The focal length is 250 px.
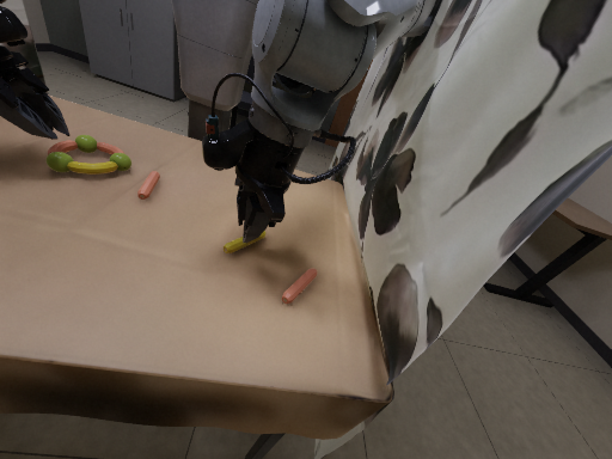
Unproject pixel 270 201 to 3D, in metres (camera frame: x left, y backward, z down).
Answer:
(0.041, -0.283, -0.032)

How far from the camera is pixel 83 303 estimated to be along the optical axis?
27.6 centimetres

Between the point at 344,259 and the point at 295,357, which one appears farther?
the point at 344,259

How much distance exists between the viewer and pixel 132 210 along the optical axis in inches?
16.04

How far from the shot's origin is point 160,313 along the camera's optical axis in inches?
11.58

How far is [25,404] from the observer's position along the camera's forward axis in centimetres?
28.7

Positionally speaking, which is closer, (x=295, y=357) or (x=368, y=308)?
(x=295, y=357)

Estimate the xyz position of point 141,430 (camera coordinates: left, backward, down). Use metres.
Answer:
(0.496, -0.740, 0.608)

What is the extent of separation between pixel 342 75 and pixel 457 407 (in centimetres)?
145.6

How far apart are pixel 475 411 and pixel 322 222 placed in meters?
1.26

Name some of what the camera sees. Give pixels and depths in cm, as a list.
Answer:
- straight stick (311, 276): 39.8 cm
- green ball (59, 164): 40.6 cm
- yellow curved stick (90, 167): 42.3 cm

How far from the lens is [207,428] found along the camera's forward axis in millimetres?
791

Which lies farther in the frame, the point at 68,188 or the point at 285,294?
the point at 68,188

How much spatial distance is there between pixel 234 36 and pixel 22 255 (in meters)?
0.59

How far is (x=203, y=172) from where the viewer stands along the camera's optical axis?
0.57 m

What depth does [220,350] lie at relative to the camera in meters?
0.28

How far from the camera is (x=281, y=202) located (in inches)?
11.43

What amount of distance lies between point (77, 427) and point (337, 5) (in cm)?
113.2
